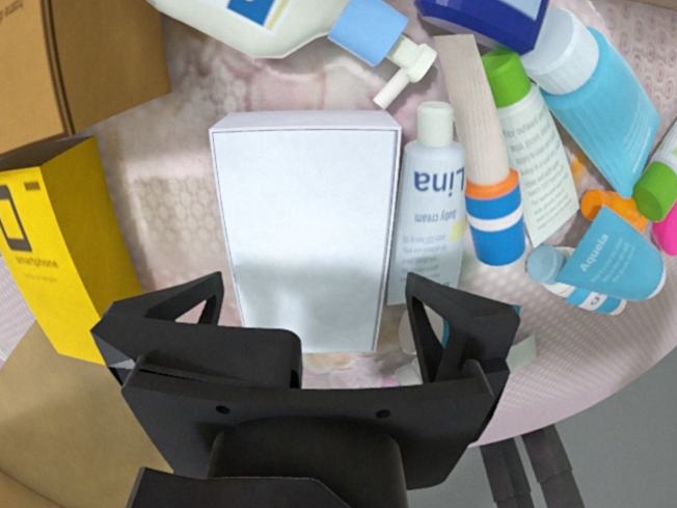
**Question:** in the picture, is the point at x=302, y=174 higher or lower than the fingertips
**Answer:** higher

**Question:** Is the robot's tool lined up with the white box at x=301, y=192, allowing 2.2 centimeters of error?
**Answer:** nope

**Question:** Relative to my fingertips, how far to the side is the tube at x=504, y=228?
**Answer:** right by 11.4 centimeters

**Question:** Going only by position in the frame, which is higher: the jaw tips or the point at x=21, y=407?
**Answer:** the jaw tips

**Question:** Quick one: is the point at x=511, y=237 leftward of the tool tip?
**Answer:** nope

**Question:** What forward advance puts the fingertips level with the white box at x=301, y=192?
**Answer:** 1.0 centimeters

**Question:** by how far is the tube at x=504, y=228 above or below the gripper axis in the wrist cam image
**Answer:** up by 2.4 centimeters

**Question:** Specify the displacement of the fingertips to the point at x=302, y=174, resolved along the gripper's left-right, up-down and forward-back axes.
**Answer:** left by 0.5 centimeters / up by 5.8 centimeters / forward by 0.9 centimeters

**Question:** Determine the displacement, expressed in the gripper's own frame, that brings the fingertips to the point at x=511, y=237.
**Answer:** right by 12.1 centimeters / up by 1.7 centimeters / forward by 1.7 centimeters

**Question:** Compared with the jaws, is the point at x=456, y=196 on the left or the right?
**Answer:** right

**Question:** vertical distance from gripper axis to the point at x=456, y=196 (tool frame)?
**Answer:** up by 4.1 centimeters

